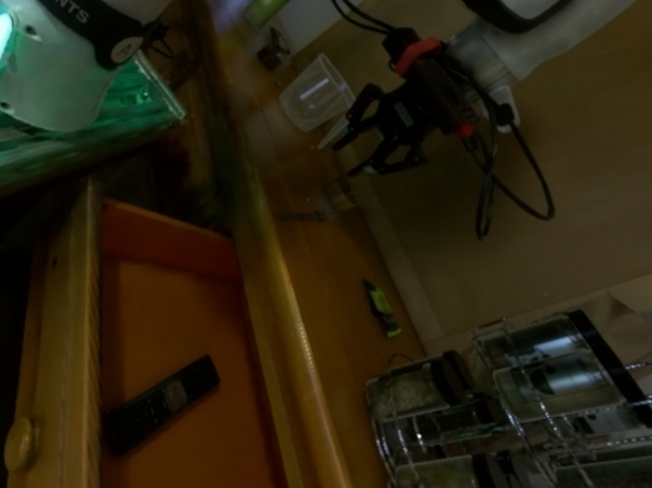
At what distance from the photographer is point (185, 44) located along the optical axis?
2.599 ft

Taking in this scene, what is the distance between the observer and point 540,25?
0.41 metres

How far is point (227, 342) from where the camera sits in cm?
67.2

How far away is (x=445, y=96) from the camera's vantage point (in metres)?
0.41

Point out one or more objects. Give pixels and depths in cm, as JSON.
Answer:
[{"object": "spice rack", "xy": [389, 437], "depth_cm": 48.1}, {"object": "spice jar", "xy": [481, 487], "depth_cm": 40.0}]

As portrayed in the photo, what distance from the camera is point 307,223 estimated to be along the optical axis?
59.3cm

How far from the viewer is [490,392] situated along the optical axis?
0.58m

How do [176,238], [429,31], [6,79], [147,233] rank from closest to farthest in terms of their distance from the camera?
[6,79]
[147,233]
[176,238]
[429,31]

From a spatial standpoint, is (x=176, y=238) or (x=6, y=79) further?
(x=176, y=238)

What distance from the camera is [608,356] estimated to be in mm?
376

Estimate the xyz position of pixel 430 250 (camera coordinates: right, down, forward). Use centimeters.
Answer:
(17.5, 0.2, 80.3)

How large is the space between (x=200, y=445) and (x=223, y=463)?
0.05 meters

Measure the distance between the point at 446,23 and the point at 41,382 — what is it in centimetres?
102.9

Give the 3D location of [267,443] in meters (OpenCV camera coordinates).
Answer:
(-0.119, 0.327, 0.658)

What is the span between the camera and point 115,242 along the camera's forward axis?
48.9cm

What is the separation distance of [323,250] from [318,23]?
39.52 inches

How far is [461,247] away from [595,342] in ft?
1.26

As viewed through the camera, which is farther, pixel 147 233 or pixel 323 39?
pixel 323 39
